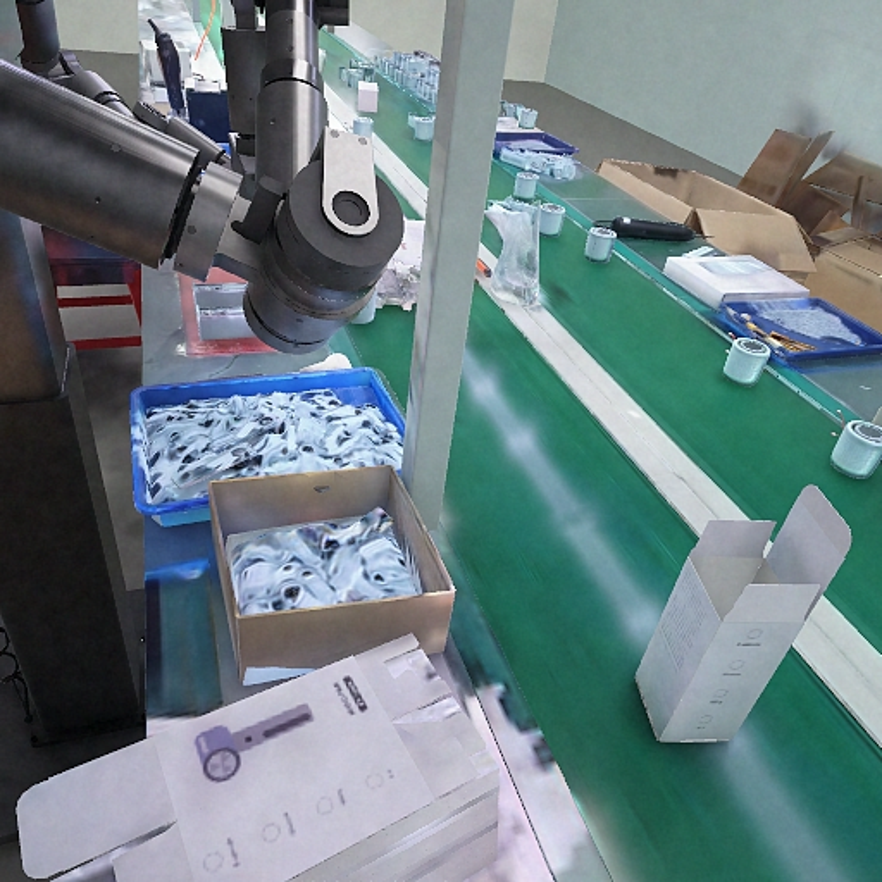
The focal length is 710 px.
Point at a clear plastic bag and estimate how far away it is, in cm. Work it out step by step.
Pixel: (517, 279)
Edges: (512, 215), (512, 304)
Size in pixels = 304 - 215 = 89 px
Physical size ≈ 15.9 cm
Depth = focal length · physical size / size in pixels = 710 · 15.9 / 89 = 126.8 cm
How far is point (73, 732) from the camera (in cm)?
125.8
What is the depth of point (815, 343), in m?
1.308
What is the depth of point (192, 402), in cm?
87.2
